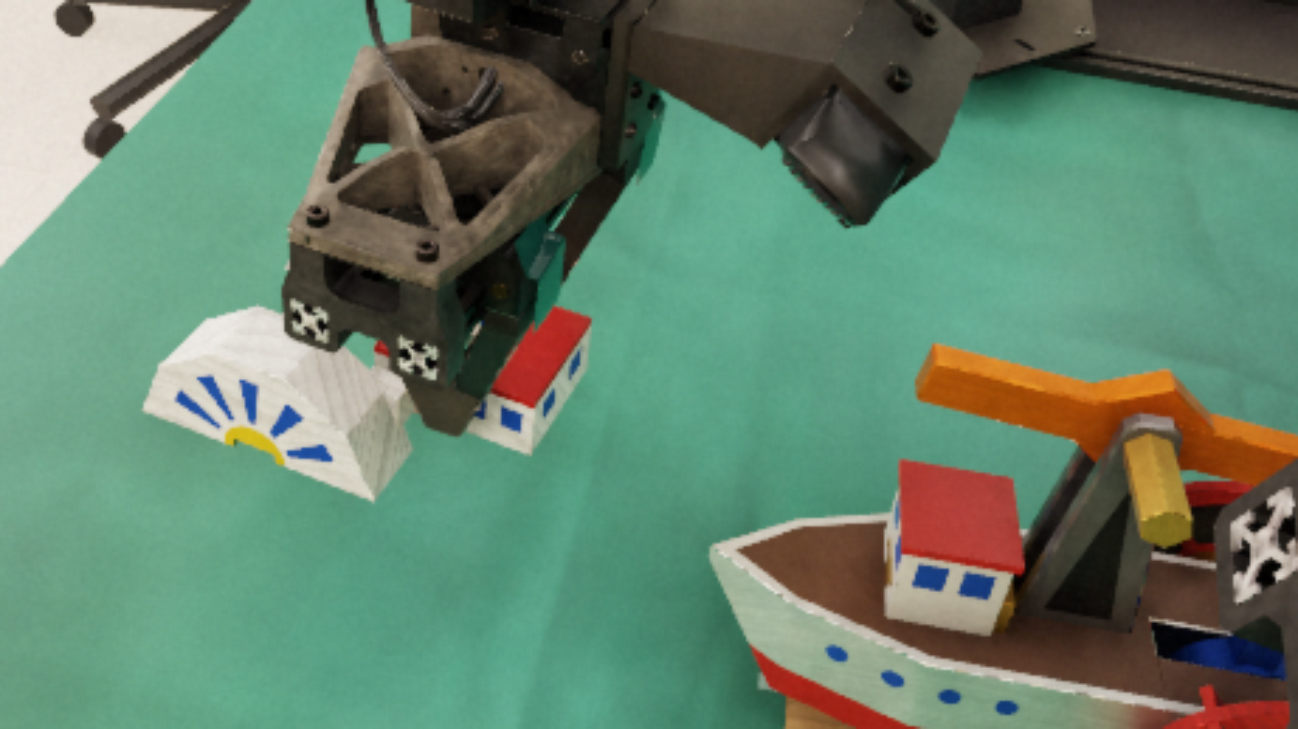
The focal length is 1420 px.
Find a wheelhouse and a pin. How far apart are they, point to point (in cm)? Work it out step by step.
Wheelhouse: pixel (953, 569), depth ~ 37.0 cm
Pin: pixel (1164, 479), depth ~ 33.3 cm
Difference in the image plane ~ 4.9 cm
Depth difference = 37.0 - 33.3 = 3.7 cm
Total distance = sqrt(difference in the image plane**2 + depth difference**2) = sqrt(4.9**2 + 3.7**2) = 6.1 cm
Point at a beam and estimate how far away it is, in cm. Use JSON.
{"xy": [1040, 401], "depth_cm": 35.2}
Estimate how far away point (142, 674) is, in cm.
41.6
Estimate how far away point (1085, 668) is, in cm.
37.5
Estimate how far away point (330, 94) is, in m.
0.691
